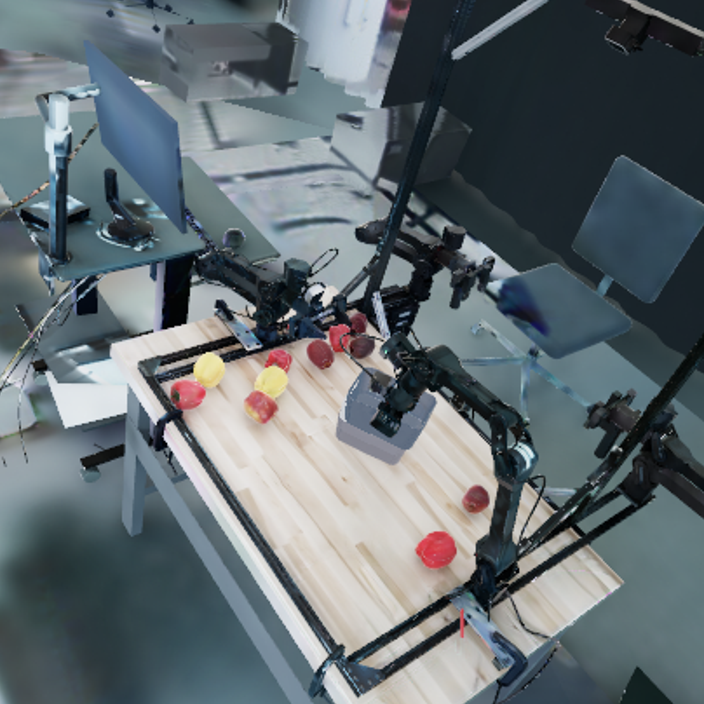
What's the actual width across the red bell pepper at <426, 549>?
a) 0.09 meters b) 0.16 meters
a

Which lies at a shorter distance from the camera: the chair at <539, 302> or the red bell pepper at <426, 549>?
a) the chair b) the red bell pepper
b

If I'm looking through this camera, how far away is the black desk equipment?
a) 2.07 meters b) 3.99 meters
a

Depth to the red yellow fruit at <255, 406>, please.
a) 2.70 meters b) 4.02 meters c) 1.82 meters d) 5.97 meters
c

